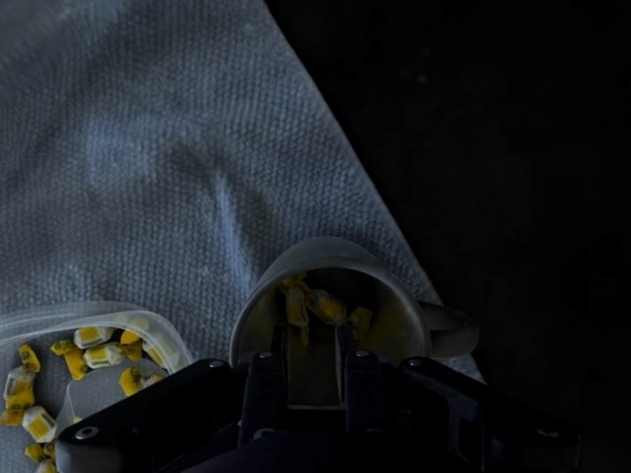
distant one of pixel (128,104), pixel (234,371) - pixel (128,104)
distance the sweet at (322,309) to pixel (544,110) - 19 cm
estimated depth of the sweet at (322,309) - 27 cm
